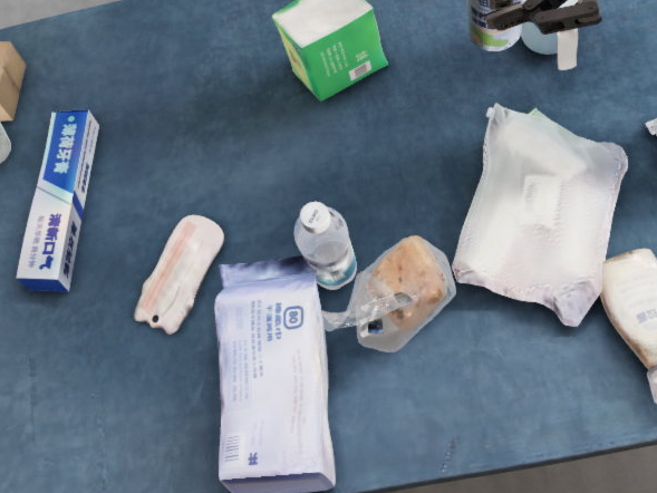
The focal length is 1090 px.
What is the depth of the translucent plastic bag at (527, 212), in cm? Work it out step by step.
True size ~ 15.1 cm
Opposite edges: (472, 200), (609, 232)
Apparent size = sqrt((609 - 472)**2 + (232 - 200)**2) = 141 px
Distance = focal length * true size / apparent size = 1090 * 15.1 / 141 = 116.7 cm
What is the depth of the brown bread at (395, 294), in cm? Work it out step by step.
True size ~ 13.1 cm
Opposite edges: (356, 332), (442, 252)
Apparent size = sqrt((442 - 356)**2 + (332 - 252)**2) = 117 px
Distance = focal length * true size / apparent size = 1090 * 13.1 / 117 = 122.0 cm
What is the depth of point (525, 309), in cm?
121.2
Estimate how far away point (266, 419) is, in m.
1.107
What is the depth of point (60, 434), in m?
1.253
